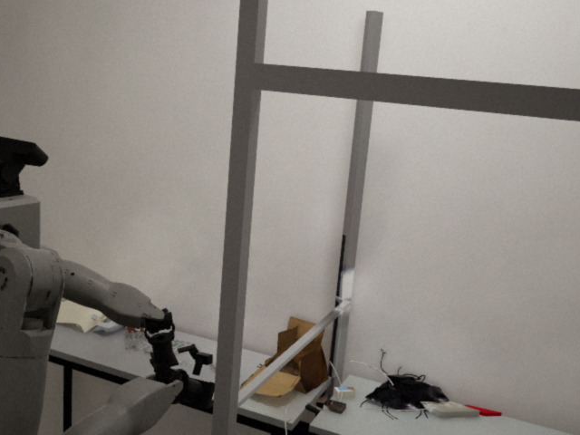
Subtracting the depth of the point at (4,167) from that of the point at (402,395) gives 0.76 m.
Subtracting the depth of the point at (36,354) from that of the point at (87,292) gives 0.60 m.
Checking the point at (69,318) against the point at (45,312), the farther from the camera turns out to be the point at (69,318).
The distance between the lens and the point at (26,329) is 1.19 m.
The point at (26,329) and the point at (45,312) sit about 0.08 m from each other.
